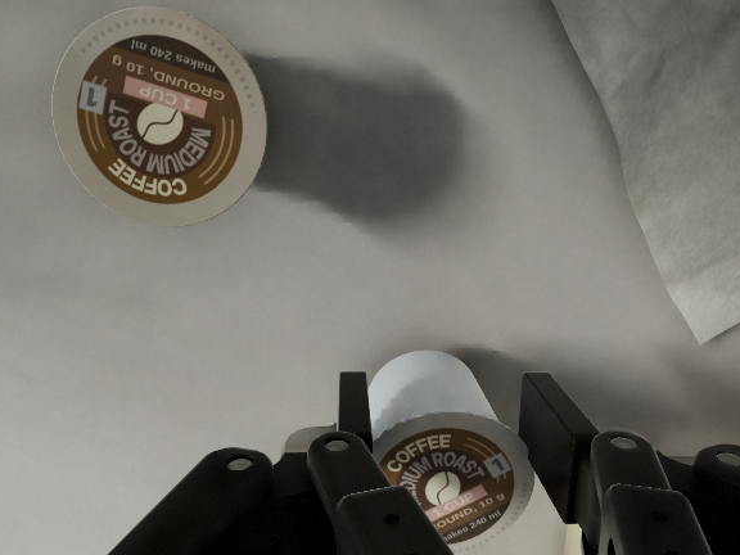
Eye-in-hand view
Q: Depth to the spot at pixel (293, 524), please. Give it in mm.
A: The depth is 111 mm.
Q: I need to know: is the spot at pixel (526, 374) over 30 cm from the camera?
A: nope
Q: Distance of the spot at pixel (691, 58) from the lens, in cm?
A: 17.8 cm, roughly.
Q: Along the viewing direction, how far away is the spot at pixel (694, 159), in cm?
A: Approximately 18.9 cm.
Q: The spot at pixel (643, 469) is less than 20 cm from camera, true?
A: yep
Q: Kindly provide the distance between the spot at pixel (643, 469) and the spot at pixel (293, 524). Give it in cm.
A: They're about 6.5 cm apart.
